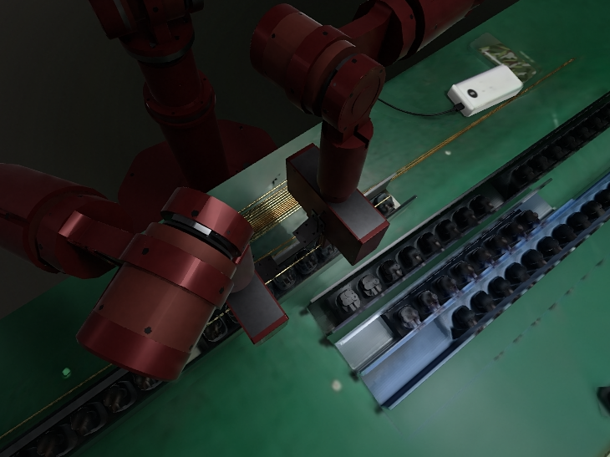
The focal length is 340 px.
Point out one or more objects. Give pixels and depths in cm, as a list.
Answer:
- long blue rail [414,363]: 55.0 cm
- black rail [441,225]: 57.3 cm
- short blue grey rail [404,307]: 52.5 cm
- white power bank [493,84]: 74.4 cm

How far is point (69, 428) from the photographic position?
44.8 centimetres

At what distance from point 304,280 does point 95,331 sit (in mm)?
367

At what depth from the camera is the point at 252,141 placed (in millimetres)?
1259

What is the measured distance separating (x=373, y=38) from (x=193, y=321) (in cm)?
26.8

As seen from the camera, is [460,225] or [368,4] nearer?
[368,4]

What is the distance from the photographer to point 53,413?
0.435 m

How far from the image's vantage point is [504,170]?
69.9cm

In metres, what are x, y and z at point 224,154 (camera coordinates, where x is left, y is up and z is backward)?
(0.218, 0.198, -0.933)

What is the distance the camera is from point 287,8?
275 millimetres

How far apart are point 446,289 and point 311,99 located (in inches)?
15.71

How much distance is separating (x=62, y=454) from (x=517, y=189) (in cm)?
82.1

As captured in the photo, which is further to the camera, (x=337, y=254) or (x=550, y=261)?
(x=550, y=261)

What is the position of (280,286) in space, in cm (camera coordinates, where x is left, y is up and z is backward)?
(3.7, -8.8, -52.4)

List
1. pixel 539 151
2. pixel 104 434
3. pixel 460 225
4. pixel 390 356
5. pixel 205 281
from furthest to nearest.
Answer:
pixel 539 151
pixel 460 225
pixel 390 356
pixel 104 434
pixel 205 281

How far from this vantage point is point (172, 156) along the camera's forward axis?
120.9 centimetres

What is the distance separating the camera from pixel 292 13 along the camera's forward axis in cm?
27.2

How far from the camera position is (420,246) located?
0.569 m
